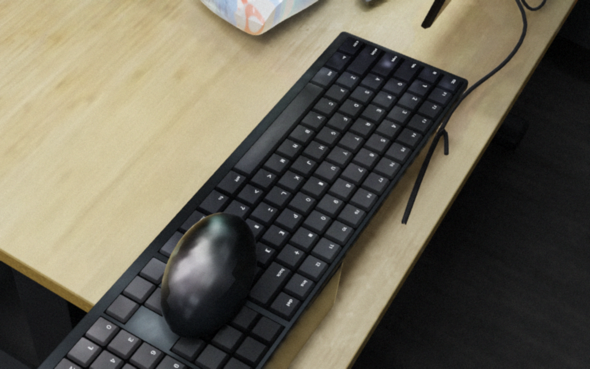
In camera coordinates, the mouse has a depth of 622 millimetres.
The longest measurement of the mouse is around 97 millimetres.
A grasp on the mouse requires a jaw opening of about 60 millimetres.
